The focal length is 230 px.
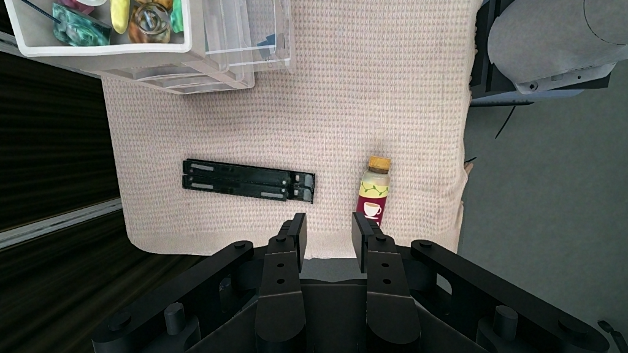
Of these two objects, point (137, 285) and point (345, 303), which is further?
point (137, 285)

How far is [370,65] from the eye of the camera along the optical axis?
1.415 feet

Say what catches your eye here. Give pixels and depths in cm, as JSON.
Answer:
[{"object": "black folded stand", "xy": [239, 184], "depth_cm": 47.3}, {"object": "bottle", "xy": [373, 180], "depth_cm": 42.1}]

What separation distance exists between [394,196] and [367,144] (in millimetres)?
121

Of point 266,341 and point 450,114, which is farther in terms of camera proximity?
point 450,114

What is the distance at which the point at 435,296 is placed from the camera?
9.9cm

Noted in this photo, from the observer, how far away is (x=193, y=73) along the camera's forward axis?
1.039ft

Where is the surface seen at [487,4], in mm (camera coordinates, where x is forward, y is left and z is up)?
(411, -309, 307)

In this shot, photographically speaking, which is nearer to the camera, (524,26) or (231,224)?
(524,26)

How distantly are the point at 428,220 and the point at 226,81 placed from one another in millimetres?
471

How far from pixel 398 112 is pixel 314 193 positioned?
0.230 metres

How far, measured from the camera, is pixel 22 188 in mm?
576

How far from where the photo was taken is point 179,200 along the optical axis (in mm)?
502

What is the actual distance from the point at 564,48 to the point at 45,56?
2.011 feet

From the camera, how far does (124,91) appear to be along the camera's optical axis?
0.462 metres

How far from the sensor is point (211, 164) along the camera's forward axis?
467 mm

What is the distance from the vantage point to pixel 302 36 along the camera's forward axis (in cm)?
42.6

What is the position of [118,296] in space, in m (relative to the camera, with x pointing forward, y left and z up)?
(0.595, 0.506, -0.309)
